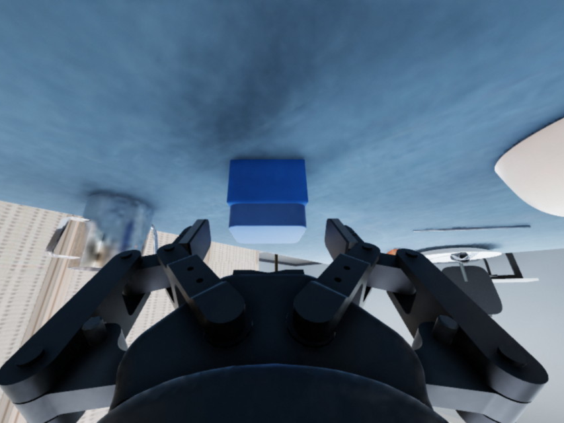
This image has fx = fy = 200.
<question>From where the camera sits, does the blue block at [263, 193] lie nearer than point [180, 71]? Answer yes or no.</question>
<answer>no</answer>
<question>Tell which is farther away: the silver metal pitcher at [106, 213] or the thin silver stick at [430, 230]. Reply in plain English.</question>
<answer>The thin silver stick lies farther out.</answer>
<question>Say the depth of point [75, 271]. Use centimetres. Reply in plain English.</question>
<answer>Somewhere near 65.5 centimetres.</answer>
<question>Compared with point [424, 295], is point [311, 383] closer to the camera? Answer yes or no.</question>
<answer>yes</answer>
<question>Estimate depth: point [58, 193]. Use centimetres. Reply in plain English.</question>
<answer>It's about 20.5 centimetres away.</answer>
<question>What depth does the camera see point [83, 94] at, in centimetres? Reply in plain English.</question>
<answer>It's roughly 10.3 centimetres from the lens.</answer>
